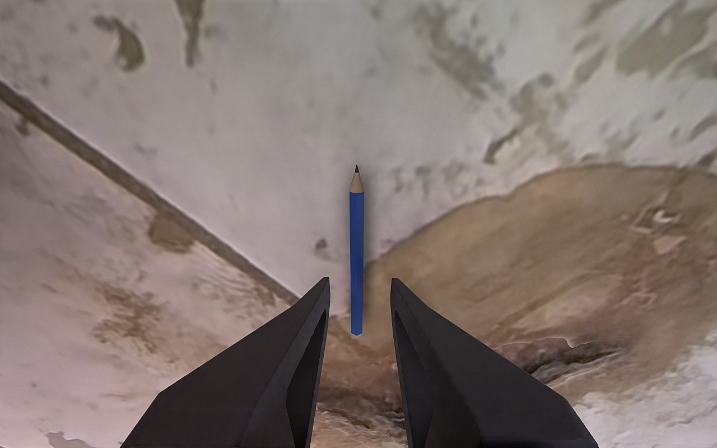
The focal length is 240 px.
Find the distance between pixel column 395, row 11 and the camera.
8.0 cm
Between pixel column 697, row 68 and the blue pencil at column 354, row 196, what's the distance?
13.6 cm
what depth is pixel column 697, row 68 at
8.7 cm
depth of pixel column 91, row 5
8.0 cm
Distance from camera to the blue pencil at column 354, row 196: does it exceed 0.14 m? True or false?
false
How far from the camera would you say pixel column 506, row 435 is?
3.6 cm
